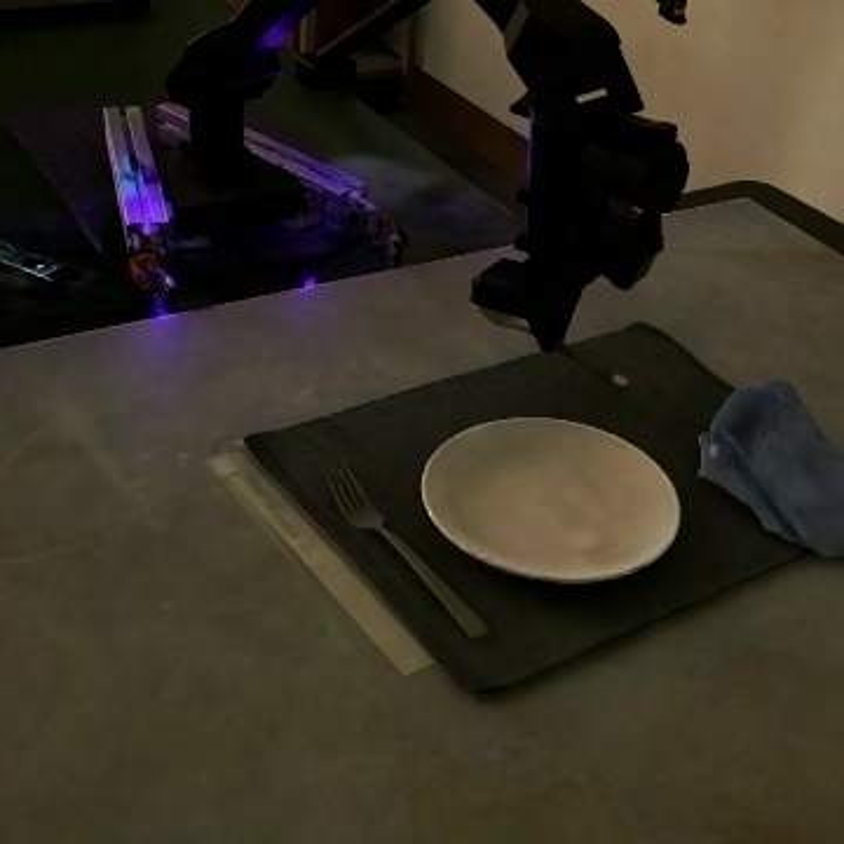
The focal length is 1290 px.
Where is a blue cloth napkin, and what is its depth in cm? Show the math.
Location: (774, 481)
Edge pixels: (762, 520), (839, 443)
Size in the image = √((839 − 762)² + (520 − 443)²) = 109 px
Physical size ≈ 8.9 cm
Distance from the camera = focal length × physical size ÷ size in the image = 1290 × 8.9 ÷ 109 = 105.3 cm
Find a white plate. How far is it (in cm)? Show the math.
Location: (523, 472)
Edge pixels: (422, 500), (679, 500)
Size in the image = 679 − 422 = 257 px
Physical size ≈ 19.7 cm
Distance from the camera = focal length × physical size ÷ size in the image = 1290 × 19.7 ÷ 257 = 98.9 cm
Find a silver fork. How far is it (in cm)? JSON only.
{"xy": [460, 610], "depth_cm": 88.5}
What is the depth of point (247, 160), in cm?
135.4
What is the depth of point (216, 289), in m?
1.277
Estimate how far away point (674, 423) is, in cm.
111.6
